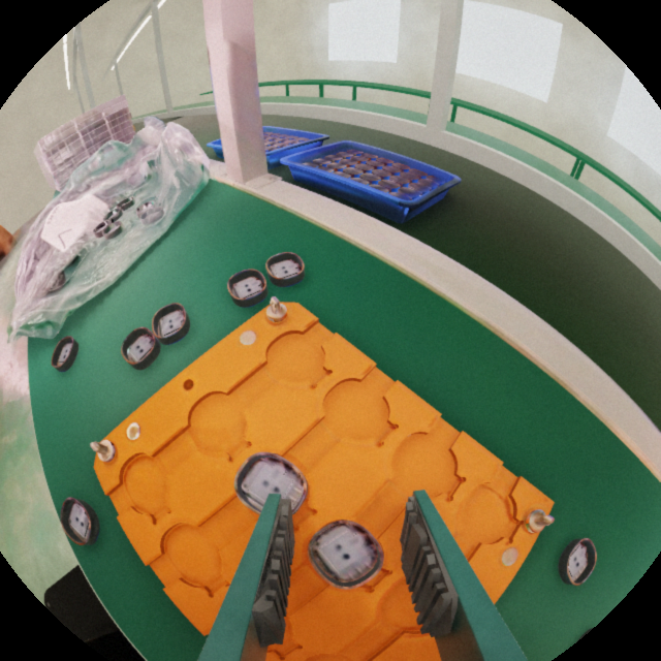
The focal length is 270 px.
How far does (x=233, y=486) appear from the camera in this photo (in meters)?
0.10

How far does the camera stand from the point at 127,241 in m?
0.22

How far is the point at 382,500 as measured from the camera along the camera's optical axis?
9.7 cm

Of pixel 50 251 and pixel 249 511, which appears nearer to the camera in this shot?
pixel 249 511

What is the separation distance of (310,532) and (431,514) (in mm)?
50

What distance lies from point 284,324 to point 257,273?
0.06 m

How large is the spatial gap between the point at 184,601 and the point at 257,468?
0.245 feet

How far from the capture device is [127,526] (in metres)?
0.08

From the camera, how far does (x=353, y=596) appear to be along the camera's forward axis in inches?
2.73

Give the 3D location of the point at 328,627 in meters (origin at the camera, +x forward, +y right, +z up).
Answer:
(0.060, -0.001, -0.114)

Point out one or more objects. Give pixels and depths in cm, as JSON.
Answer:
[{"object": "upright post", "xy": [242, 163], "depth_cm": 25.3}, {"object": "clear plastic bag", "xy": [177, 170], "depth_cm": 21.8}, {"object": "blue tray", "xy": [409, 210], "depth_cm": 28.2}, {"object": "rounded component", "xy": [285, 264], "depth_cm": 19.2}]

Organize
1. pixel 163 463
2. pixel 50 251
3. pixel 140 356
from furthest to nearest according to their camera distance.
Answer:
1. pixel 50 251
2. pixel 140 356
3. pixel 163 463

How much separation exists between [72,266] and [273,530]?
32.8cm

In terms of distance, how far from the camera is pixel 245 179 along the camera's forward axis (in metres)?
0.27

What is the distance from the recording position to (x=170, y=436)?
107 millimetres

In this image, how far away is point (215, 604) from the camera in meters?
0.06

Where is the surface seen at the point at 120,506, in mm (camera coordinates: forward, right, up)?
(85, -101, -85)

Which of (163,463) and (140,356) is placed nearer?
(163,463)
